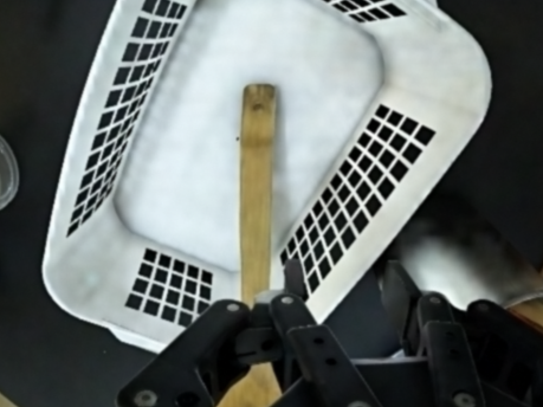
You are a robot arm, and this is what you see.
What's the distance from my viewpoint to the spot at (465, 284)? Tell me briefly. In this image, the depth of the spot at (465, 284) is roughly 0.222 m.
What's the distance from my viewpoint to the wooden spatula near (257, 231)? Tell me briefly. In this image, the depth of the wooden spatula near (257, 231) is roughly 0.257 m.
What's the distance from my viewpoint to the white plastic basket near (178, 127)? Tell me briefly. In this image, the depth of the white plastic basket near (178, 127) is roughly 0.283 m.
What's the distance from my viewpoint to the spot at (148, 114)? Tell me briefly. In this image, the depth of the spot at (148, 114) is roughly 0.277 m.
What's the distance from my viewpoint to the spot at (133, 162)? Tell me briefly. In this image, the depth of the spot at (133, 162) is roughly 0.295 m.
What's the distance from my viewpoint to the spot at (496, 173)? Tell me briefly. In this image, the depth of the spot at (496, 173) is roughly 0.319 m.
